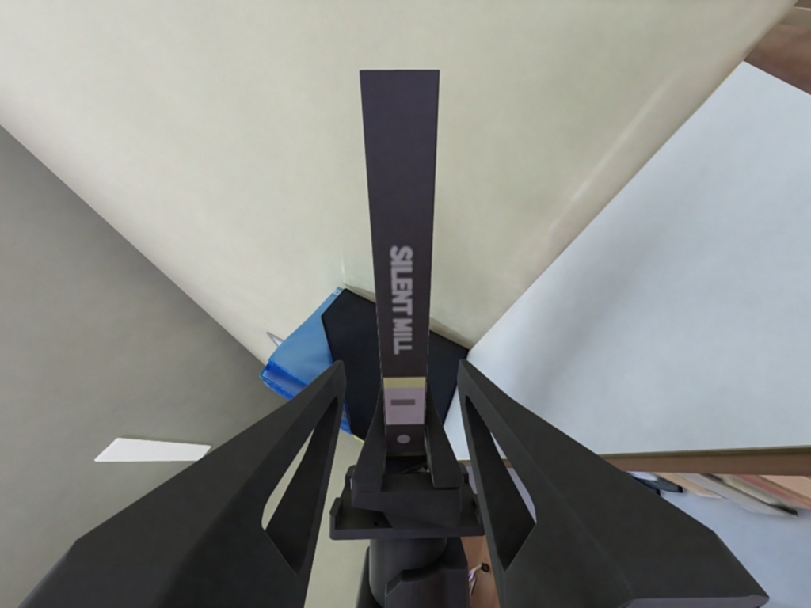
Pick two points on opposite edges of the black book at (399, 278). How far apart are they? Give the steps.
True span ≈ 20.1 cm
Edges: (399, 69), (399, 452)
Span in pixels = 452 - 69 = 383 px
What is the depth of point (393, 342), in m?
0.129
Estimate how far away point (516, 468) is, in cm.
5.7
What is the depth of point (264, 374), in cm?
44.4
